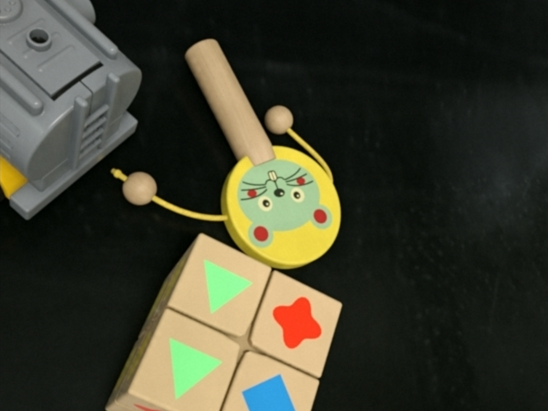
the yellow rattle drum at (294,229) or pixel (503,299) farther away: pixel (503,299)
depth of pixel (56,395): 0.186 meters
pixel (101,242) depth estimate: 0.210 meters
nearer of pixel (544,216) and pixel (362,273): pixel (362,273)
